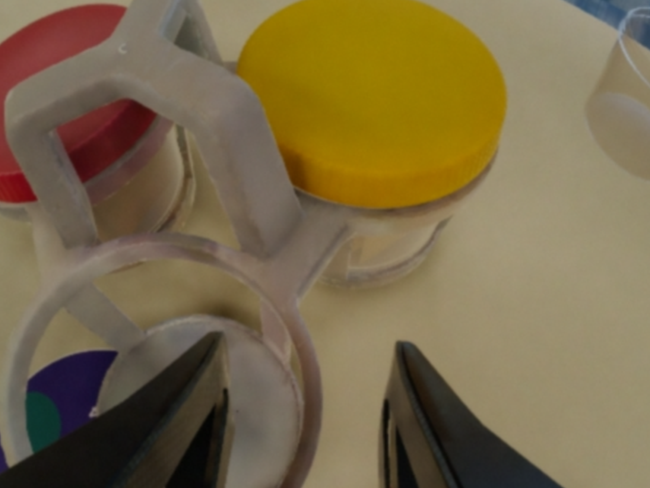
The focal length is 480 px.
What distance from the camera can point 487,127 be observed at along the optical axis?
13.6 cm

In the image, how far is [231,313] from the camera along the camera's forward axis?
0.203 m

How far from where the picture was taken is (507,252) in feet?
0.720

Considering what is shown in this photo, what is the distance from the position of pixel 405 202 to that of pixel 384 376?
0.087m

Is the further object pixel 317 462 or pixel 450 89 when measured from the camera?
pixel 317 462

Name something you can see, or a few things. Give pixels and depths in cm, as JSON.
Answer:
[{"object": "grey holder", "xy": [287, 228], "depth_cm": 13.3}]

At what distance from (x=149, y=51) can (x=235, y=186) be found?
0.037 meters

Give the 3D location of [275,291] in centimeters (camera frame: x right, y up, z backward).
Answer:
(-1.4, -1.3, -13.0)

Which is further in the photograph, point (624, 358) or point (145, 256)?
point (624, 358)

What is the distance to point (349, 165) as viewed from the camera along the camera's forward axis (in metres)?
0.128

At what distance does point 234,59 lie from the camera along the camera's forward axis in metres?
0.275

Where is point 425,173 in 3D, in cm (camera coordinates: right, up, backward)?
(2.8, 2.0, -12.9)

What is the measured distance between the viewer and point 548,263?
21.7 centimetres

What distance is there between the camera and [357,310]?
205mm

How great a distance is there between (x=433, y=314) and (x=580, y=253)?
88mm

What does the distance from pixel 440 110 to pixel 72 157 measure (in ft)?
0.377

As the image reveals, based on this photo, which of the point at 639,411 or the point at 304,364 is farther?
the point at 639,411

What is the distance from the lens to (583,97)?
272 mm
